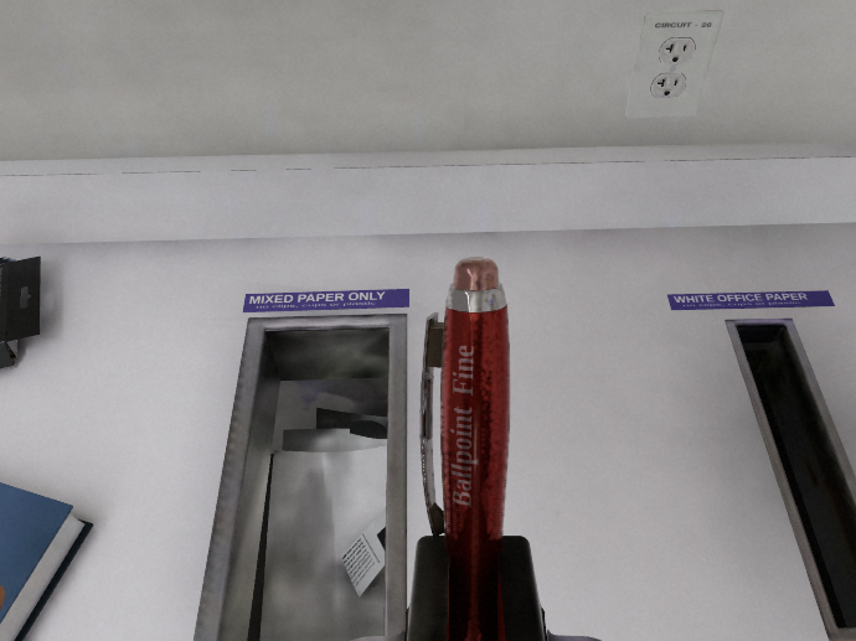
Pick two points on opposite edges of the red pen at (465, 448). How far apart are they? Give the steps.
Actual size: about 1.7 cm
Opposite edges: (420, 448), (508, 448)
Size in pixels = 508 - 420 = 88 px
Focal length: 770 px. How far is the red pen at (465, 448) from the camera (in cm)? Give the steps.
Distance = focal length * actual size / size in pixels = 770 * 1.7 / 88 = 14.9 cm
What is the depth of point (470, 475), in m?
0.139
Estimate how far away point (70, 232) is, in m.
0.856
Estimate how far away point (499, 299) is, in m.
0.135
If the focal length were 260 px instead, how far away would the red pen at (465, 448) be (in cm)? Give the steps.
Distance = focal length * actual size / size in pixels = 260 * 1.7 / 88 = 5.0 cm
